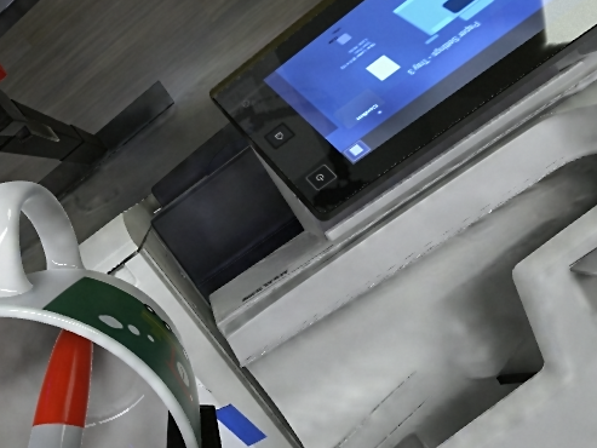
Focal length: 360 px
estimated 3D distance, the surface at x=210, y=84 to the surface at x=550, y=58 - 109.3 cm
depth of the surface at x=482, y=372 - 40.3 cm
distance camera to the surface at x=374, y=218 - 38.0 cm
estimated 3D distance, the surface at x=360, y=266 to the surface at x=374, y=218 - 6.3 cm
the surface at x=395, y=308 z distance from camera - 38.1 cm
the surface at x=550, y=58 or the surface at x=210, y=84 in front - The surface at x=550, y=58
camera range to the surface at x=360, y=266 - 33.5 cm
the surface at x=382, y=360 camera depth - 38.0 cm
